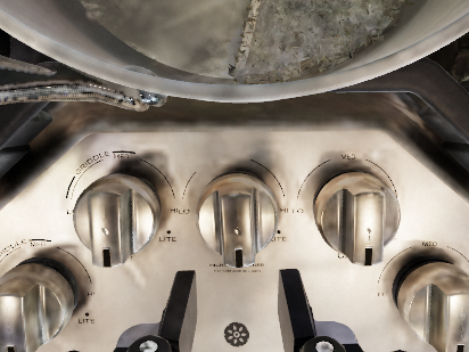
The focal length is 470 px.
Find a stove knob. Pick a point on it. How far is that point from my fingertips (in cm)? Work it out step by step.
Where the fingertips would meet: pixel (237, 292), depth ~ 17.6 cm
Stove knob: pixel (236, 236), depth ~ 22.0 cm
Forward = object depth - fingertip depth = 22.0 - 17.6 = 4.4 cm
Right of the fingertips ~ -0.1 cm
Down from the fingertips ~ -1.3 cm
Straight-line distance = sqrt(forward**2 + right**2 + down**2) = sqrt(4.4**2 + (-0.1)**2 + (-1.3)**2) = 4.6 cm
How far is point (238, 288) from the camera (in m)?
0.268
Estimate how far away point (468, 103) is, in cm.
22.2
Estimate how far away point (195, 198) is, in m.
0.258
